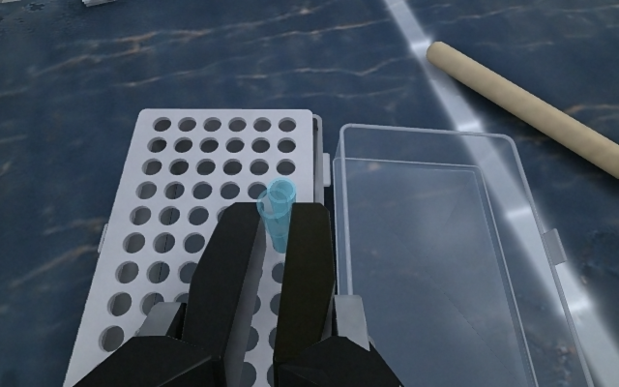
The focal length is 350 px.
What is the separation between the fingertips and the wooden stick at (438, 50)? Answer: about 18.8 centimeters
